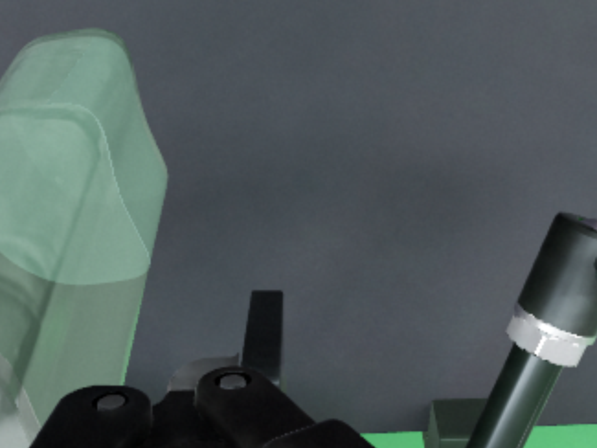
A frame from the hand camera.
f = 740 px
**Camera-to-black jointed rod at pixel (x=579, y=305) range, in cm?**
~25.8 centimeters

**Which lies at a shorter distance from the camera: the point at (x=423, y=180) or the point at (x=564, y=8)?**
the point at (x=564, y=8)

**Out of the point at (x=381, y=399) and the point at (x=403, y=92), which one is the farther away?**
the point at (x=381, y=399)

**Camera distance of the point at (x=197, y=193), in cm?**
~41.6 centimeters

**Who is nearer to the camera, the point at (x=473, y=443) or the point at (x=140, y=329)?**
the point at (x=473, y=443)

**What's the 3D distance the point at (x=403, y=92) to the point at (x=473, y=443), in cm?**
~18.0 centimeters

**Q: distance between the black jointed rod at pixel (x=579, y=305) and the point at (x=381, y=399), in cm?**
~29.0 centimeters

